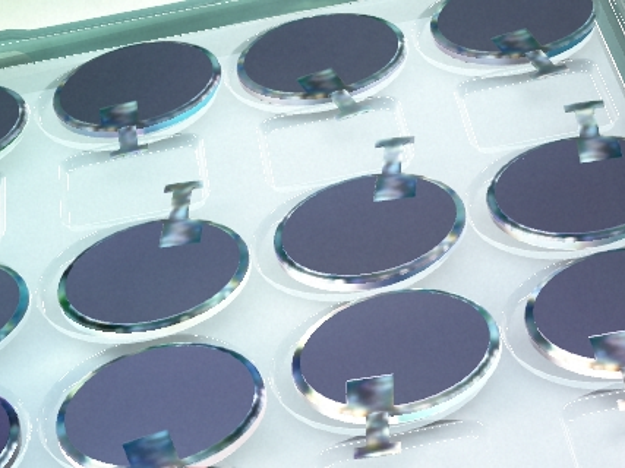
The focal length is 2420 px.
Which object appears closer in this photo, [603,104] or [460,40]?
[603,104]

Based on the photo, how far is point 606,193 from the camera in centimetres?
56.1

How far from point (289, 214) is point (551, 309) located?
0.261 ft

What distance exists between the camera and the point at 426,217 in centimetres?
56.3

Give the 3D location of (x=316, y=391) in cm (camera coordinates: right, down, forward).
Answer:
(0.1, 3.3, 51.4)

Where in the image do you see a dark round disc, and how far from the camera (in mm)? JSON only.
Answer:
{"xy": [382, 367], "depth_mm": 517}

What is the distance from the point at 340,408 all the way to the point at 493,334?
0.126 feet

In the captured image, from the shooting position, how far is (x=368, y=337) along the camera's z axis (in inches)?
20.77

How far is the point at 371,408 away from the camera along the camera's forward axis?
0.506 metres

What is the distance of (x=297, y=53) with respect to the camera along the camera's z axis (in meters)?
0.643

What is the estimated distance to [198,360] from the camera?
530mm

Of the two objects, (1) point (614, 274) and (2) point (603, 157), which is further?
(2) point (603, 157)

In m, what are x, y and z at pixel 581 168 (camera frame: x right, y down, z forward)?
(0.064, -0.015, 0.572)

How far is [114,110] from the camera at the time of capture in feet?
2.076

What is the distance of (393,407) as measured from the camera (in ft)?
1.657

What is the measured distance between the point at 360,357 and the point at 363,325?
0.012 m

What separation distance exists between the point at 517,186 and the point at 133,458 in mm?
122
